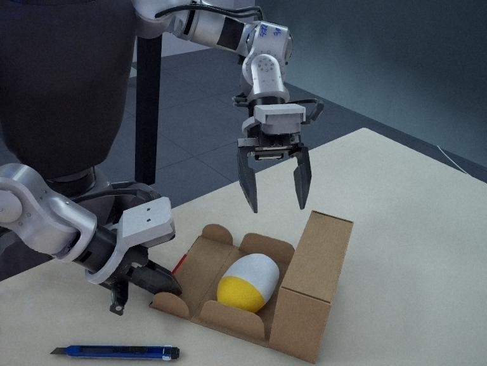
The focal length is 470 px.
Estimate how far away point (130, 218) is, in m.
0.520
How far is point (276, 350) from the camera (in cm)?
52.7
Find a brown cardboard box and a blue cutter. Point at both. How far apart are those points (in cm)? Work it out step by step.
Brown cardboard box: at (301, 272), depth ≈ 50.1 cm
Blue cutter: at (106, 352), depth ≈ 50.2 cm
Difference across the image ≈ 22.6 cm
Depth difference = 50.2 − 50.1 = 0.1 cm
Distance = √(difference across the image² + depth difference²) = √(22.6² + 0.1²) = 22.6 cm
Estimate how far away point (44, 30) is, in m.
0.580
